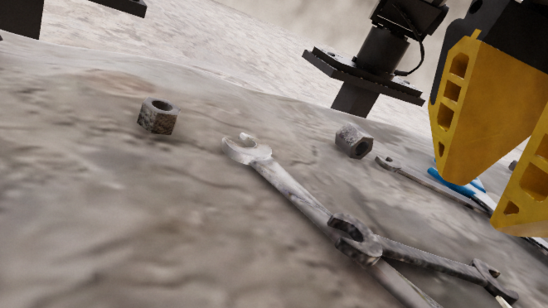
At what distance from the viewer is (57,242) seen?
4.12 inches

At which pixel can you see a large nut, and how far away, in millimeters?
[354,137], 264 millimeters

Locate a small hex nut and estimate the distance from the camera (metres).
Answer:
[164,117], 0.173 metres

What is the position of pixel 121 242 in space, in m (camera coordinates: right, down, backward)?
(-0.049, 0.028, -0.114)

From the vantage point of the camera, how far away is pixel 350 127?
0.272 m

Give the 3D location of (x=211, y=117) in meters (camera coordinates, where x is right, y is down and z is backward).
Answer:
(-0.038, -0.022, -0.220)

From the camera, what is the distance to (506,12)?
141 mm

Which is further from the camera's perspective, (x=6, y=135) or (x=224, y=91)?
(x=224, y=91)

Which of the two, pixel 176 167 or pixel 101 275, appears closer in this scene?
pixel 101 275

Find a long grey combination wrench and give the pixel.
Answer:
(259, 156)

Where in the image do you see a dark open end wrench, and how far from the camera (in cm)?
(366, 252), 14.6 cm

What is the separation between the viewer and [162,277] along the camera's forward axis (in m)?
0.109

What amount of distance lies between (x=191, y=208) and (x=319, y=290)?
57mm

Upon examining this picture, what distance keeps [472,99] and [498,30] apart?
0.027 meters

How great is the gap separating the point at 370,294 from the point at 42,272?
11.0cm

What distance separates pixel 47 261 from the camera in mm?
98

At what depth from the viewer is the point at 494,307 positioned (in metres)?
0.169

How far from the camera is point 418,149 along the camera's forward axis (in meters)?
0.378

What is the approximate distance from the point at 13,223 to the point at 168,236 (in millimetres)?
46

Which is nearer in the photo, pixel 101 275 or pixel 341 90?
pixel 101 275

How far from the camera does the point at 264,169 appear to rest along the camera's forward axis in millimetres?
183
